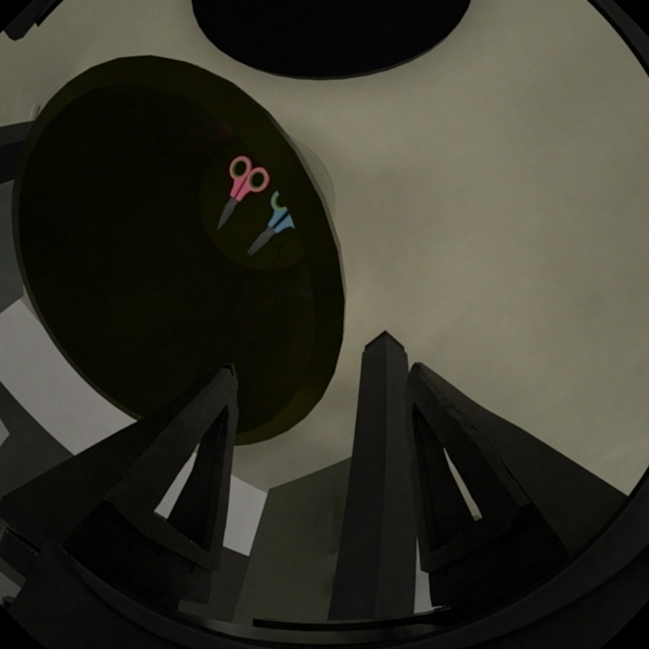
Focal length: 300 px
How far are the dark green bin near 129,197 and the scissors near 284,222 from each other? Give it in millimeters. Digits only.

216

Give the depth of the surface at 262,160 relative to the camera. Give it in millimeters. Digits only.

108

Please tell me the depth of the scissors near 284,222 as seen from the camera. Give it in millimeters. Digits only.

404

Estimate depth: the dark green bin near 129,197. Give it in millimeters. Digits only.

267

